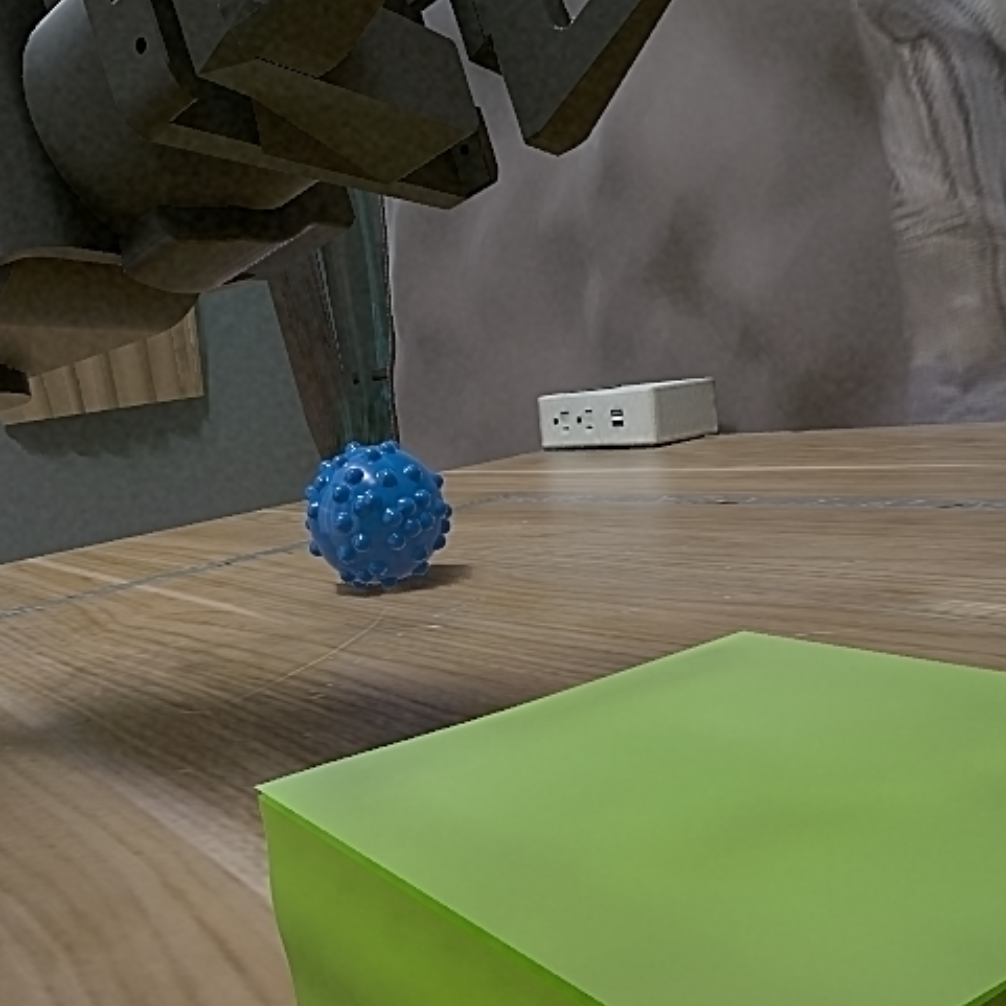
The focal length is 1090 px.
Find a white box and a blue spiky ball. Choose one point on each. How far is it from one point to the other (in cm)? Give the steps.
White box: at (607, 425), depth ≈ 87.9 cm
Blue spiky ball: at (402, 519), depth ≈ 43.2 cm
Gap in the image plane ≈ 20.3 cm
Depth gap = 87.9 - 43.2 = 44.7 cm
Distance = √(gap in the image plane² + depth gap²) = √(20.3² + 44.7²) = 49.1 cm
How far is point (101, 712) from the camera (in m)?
0.33
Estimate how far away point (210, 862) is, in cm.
20.8
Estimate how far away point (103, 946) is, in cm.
18.1
